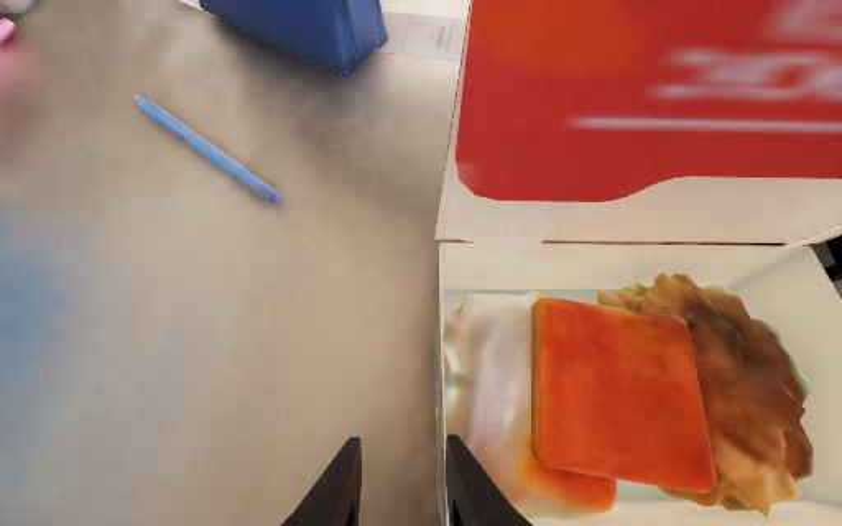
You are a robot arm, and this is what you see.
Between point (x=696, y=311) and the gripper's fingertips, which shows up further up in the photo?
In the photo, point (x=696, y=311) appears further up.
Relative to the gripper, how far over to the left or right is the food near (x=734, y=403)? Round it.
About 0.13 meters to the right, I think.
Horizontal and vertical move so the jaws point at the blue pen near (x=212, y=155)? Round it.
Adjust 0.12 meters to the left and 0.08 meters up.
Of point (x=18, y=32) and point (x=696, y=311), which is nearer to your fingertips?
Closest is point (x=696, y=311).
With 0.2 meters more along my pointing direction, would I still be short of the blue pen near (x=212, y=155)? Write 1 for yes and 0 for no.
0
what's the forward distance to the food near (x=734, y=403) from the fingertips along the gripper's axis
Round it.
Around 0.03 meters forward.
